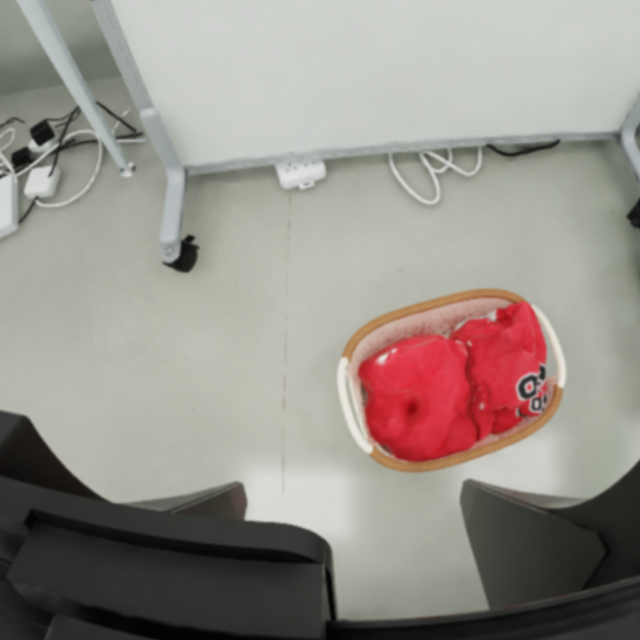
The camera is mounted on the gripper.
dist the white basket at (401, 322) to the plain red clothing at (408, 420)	14.3 centimeters
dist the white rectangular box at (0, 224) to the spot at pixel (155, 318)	47.2 centimeters
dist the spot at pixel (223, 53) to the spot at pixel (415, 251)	48.3 centimeters
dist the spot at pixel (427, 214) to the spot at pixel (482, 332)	32.0 centimeters
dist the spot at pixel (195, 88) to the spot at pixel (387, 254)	44.7 centimeters
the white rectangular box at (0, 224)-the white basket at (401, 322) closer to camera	The white basket
